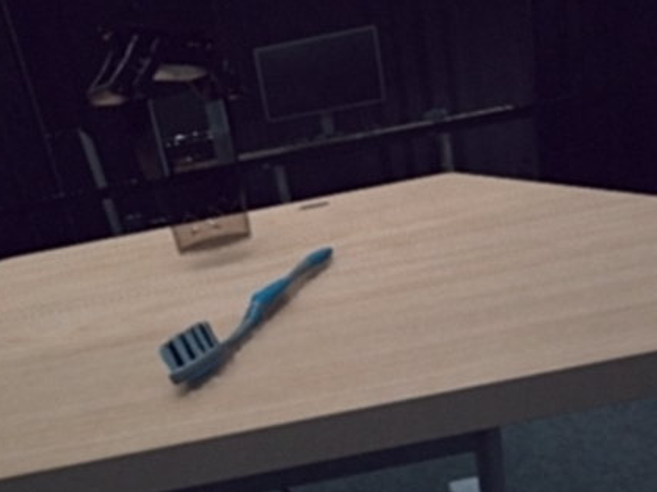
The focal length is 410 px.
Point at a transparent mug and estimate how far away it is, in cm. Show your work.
Location: (188, 206)
Endpoints: (190, 134), (213, 252)
Size in the image = sqrt((213 - 190)^2 + (252 - 134)^2) = 120 px
Actual size ≈ 9.9 cm
Depth = focal length * actual size / size in the image = 410 * 9.9 / 120 = 33.8 cm
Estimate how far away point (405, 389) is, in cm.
14.0
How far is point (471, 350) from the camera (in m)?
0.156
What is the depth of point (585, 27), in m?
1.249
